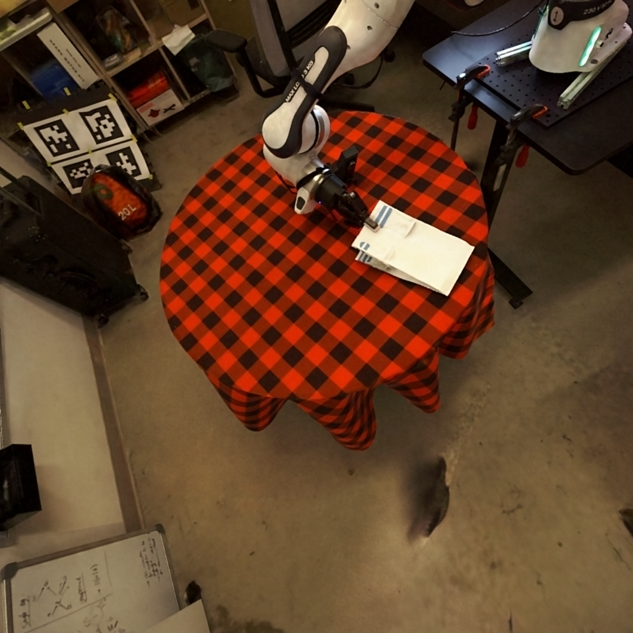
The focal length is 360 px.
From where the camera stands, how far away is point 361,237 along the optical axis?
0.858m

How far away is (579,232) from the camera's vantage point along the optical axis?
1581 millimetres

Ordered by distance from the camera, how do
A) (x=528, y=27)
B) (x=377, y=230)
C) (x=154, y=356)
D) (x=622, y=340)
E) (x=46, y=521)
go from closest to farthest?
(x=377, y=230), (x=528, y=27), (x=46, y=521), (x=622, y=340), (x=154, y=356)

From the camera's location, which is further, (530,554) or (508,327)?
(508,327)

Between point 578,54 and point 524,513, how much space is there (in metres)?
1.349

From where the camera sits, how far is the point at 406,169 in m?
1.002

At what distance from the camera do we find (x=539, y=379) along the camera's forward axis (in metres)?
1.393

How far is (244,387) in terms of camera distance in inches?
34.11

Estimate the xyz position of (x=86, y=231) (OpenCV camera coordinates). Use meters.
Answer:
(-1.171, -0.433, 1.847)

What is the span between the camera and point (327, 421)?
3.067 ft

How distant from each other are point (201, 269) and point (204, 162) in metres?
1.607

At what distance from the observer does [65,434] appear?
143.0cm

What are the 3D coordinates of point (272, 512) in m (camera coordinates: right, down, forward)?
(-0.172, 0.773, 1.432)

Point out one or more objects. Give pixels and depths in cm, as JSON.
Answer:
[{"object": "white towel", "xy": [428, 267], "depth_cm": 84.0}]

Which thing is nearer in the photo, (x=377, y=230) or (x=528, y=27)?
(x=377, y=230)

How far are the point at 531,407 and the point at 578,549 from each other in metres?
0.457

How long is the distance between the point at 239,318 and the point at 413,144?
0.692 meters

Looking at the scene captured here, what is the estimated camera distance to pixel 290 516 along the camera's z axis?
1411mm
